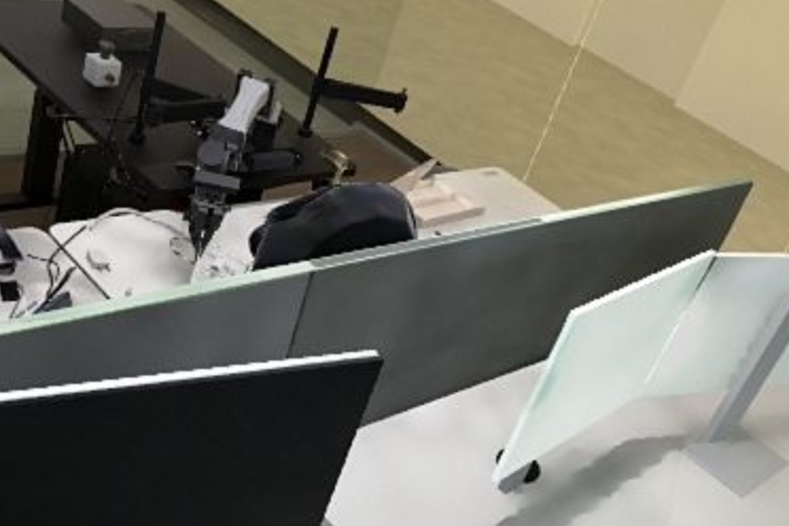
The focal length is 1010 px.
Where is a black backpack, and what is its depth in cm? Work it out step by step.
Pixel: (336, 206)
Endpoints: (250, 236), (410, 205)
Apparent span = √((410 − 250)² + (236 − 205)²) = 163 px
True span ≈ 28.7 cm
Depth = focal length × true span ÷ apparent span = 1010 × 28.7 ÷ 163 = 177.8 cm
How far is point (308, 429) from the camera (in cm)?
112.2
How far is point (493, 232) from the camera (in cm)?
187.2
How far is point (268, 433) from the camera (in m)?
1.089
